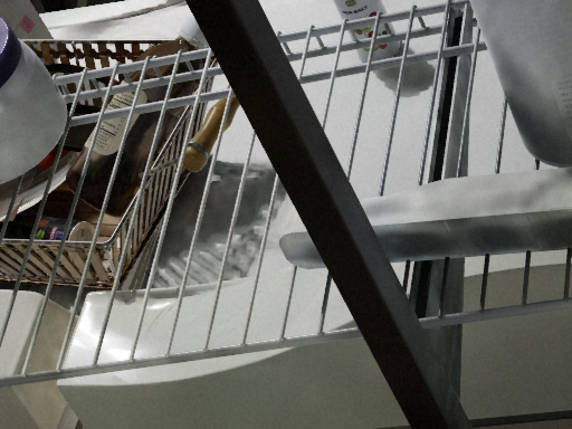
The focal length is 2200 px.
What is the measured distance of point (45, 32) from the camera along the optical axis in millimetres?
2187

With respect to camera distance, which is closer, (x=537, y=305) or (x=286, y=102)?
(x=286, y=102)

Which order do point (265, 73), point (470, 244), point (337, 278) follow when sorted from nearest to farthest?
point (265, 73) < point (337, 278) < point (470, 244)

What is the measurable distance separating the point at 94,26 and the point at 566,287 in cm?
103.6

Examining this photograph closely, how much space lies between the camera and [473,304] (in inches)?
61.47

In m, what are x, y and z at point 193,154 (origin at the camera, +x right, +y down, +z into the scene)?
(-0.074, -0.048, 1.774)

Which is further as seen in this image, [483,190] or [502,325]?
[502,325]

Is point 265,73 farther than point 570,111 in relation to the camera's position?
No

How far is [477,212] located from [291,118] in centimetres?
18.6

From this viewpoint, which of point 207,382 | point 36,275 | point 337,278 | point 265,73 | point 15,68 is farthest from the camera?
point 36,275

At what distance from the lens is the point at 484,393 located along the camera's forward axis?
5.350 ft

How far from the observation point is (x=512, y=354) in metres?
1.593

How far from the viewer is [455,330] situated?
4.425 ft

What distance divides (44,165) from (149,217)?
10.9 centimetres

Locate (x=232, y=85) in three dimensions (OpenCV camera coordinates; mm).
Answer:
(-27, -66, 1134)

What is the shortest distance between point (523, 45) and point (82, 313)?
622mm

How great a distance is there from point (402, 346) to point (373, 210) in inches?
4.02

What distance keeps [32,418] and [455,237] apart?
1.901ft

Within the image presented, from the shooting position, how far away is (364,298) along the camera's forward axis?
1235 mm

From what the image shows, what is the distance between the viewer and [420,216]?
1.306m

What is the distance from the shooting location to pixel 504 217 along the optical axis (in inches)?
50.47

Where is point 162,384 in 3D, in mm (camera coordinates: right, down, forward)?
(-95, 131, 1699)

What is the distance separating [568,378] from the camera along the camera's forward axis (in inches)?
62.96
